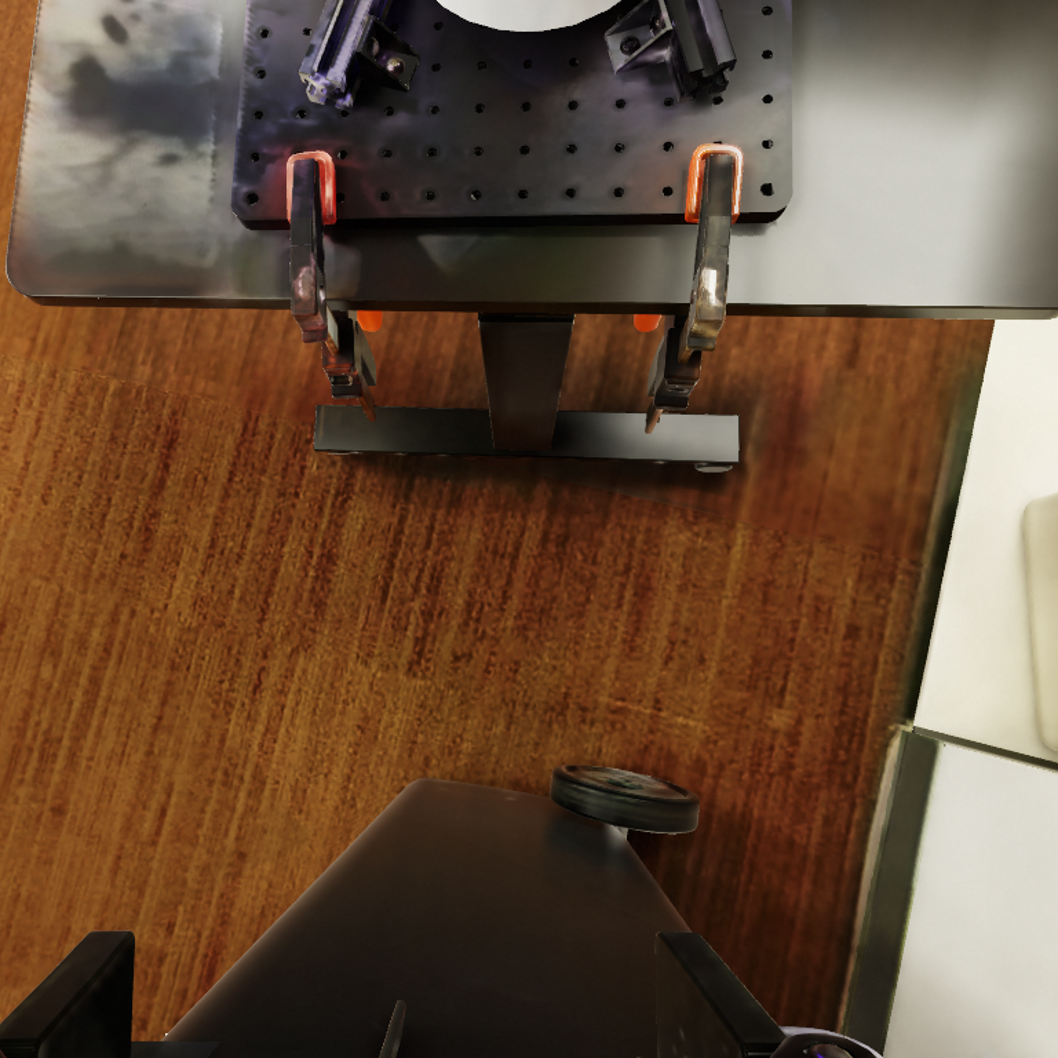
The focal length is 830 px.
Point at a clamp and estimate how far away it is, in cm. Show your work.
Position in the image: (667, 374)
Edges: (674, 410), (726, 144)
Size in the image = sqrt((726 - 674)^2 + (410 - 144)^2) = 271 px
Actual size ≈ 15.0 cm
Depth = focal length * actual size / size in the image = 830 * 15.0 / 271 = 45.9 cm
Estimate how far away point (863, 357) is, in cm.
121.4
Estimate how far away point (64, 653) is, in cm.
132.2
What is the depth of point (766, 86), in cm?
43.9
